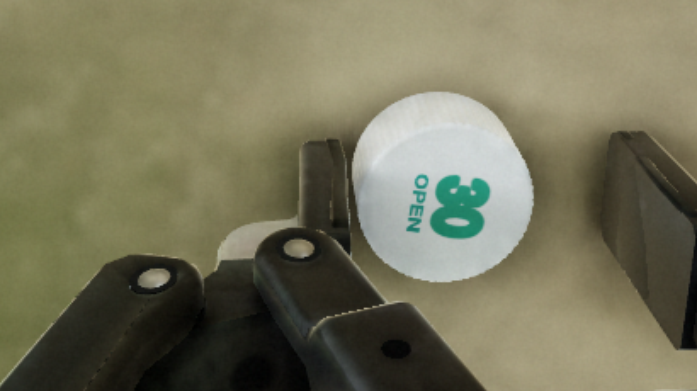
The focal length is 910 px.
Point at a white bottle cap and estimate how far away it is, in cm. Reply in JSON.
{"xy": [412, 196], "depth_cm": 15.2}
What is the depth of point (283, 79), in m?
0.161
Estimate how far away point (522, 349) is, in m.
0.181
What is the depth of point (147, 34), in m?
0.157
